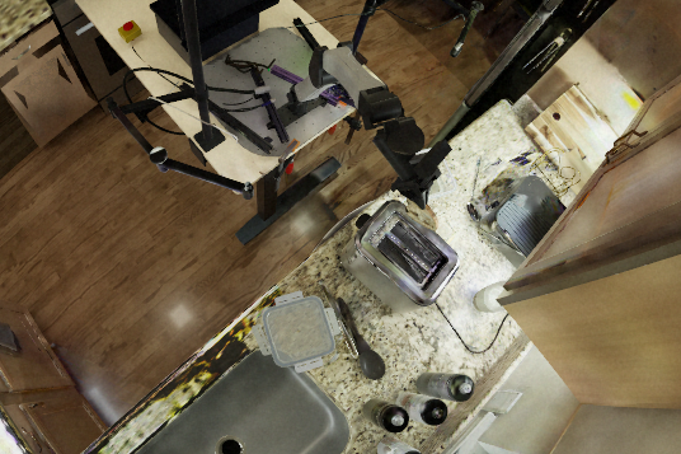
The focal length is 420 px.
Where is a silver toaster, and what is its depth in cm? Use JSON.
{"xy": [386, 270], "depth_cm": 103.0}
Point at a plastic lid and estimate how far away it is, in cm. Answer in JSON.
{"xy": [309, 323], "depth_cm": 115.5}
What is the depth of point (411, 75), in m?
2.556
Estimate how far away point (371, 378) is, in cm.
114.0
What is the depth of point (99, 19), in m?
1.251
